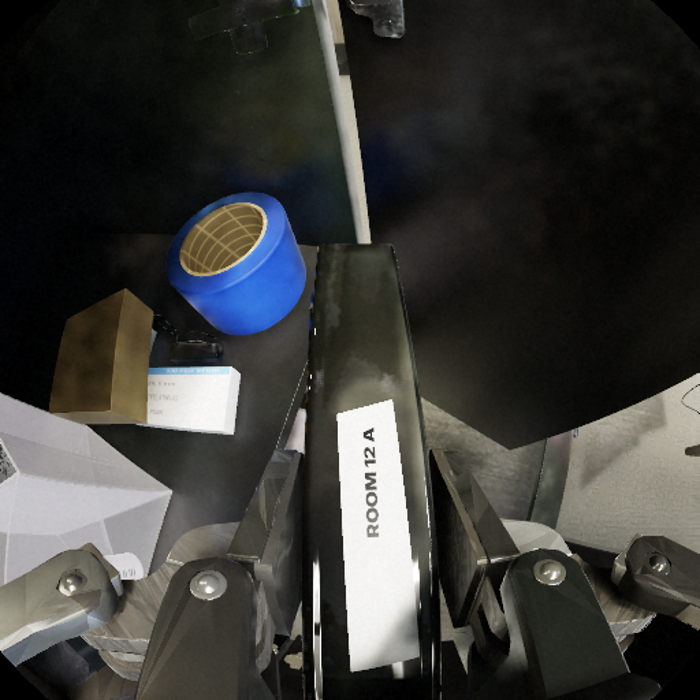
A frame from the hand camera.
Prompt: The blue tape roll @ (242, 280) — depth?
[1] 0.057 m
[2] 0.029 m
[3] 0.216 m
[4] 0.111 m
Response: 3

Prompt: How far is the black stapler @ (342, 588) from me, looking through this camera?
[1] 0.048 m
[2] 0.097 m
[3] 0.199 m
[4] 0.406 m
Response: 1

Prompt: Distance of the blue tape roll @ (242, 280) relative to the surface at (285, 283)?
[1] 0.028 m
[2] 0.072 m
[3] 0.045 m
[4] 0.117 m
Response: 3

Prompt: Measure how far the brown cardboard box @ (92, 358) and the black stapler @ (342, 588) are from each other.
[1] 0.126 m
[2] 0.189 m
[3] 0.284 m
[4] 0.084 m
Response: 3

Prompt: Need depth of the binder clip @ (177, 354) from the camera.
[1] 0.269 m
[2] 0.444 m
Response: 1

